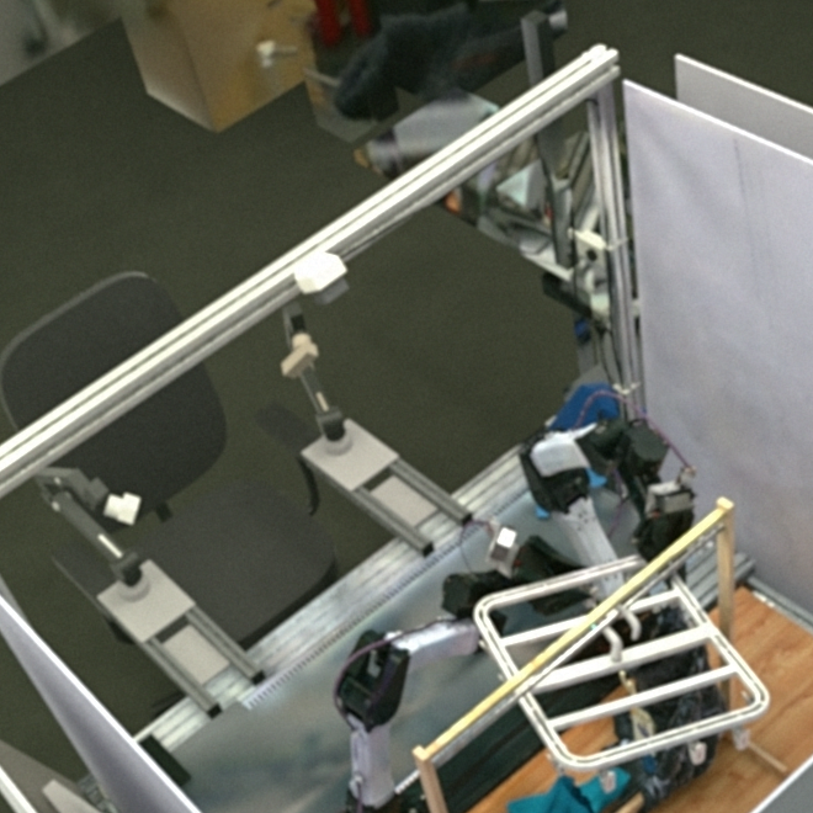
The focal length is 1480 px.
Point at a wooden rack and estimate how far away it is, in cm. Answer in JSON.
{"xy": [458, 729], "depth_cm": 201.9}
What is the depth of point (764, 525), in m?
2.763
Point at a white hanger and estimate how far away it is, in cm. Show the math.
Location: (570, 674)
Edges: (556, 773), (726, 641)
Apparent span = √((726 − 556)² + (773 − 641)²) = 215 px
True span ≈ 33.0 cm
Depth = focal length × true span / apparent span = 1480 × 33.0 / 215 = 227.2 cm
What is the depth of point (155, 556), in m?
3.594
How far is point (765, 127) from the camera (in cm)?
230.7
